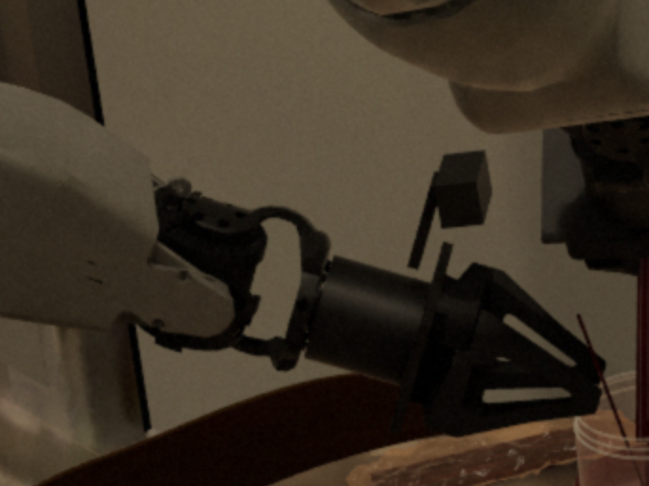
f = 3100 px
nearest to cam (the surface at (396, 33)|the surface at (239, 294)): The surface at (396, 33).
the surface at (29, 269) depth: 1.6 metres.
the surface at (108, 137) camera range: 1.6 metres.
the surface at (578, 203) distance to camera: 1.6 metres.
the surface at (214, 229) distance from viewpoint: 1.6 metres.
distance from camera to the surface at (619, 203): 1.6 metres.
